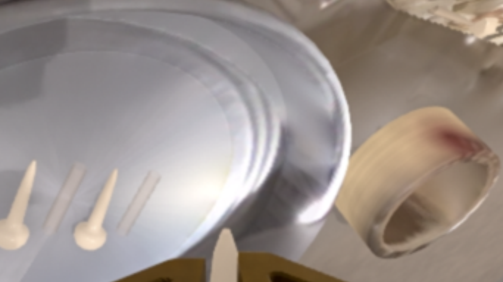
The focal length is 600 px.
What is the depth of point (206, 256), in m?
0.36
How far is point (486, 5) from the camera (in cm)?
29.5
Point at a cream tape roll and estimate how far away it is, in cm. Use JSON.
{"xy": [440, 185], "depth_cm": 41.6}
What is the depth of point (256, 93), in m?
0.28
